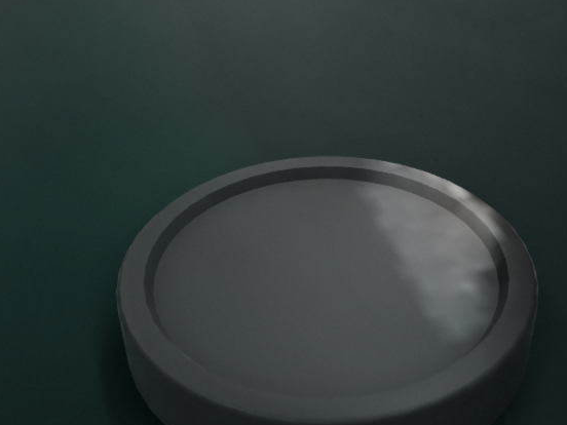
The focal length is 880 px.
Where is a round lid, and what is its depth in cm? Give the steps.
Location: (403, 351)
Endpoints: (119, 319), (534, 319)
Size in pixels = 534 - 119 = 415 px
True size ≈ 9.6 cm
Distance from the camera = focal length × true size / size in pixels = 880 × 9.6 / 415 = 20.4 cm
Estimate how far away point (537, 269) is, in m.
0.25
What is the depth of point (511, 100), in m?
0.32
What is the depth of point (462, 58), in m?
0.35
